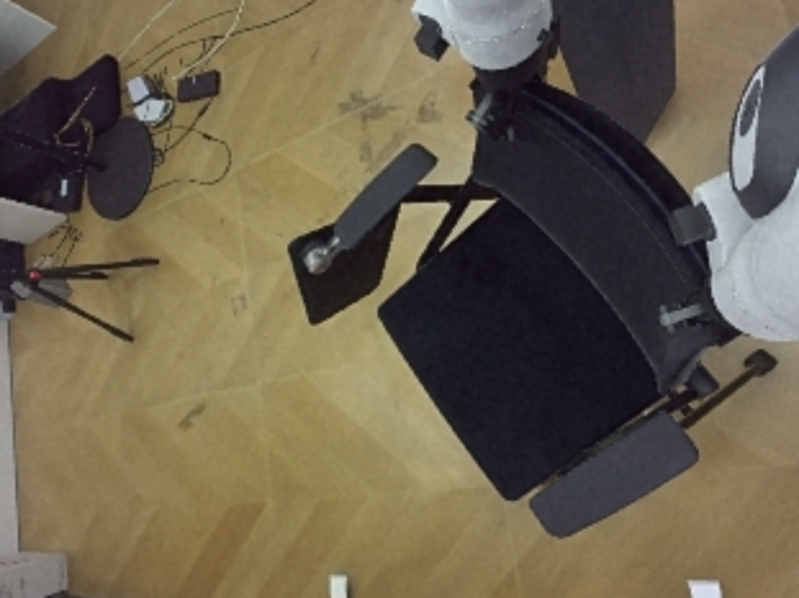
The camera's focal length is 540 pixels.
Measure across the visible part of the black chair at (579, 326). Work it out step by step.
Real span ≈ 63.2 cm
Edges: (394, 159), (690, 427)
Span in pixels = √((690 - 394)² + (427 - 159)²) = 399 px
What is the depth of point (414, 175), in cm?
84.5
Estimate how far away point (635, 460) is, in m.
0.667
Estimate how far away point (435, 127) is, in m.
1.580
